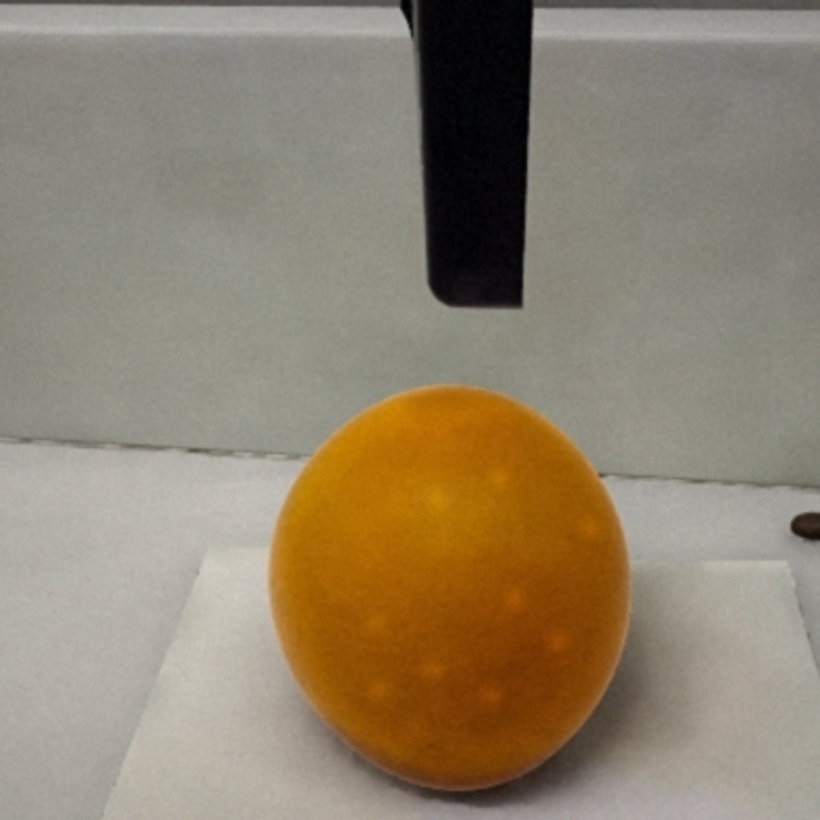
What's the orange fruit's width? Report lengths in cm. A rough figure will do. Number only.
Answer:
6
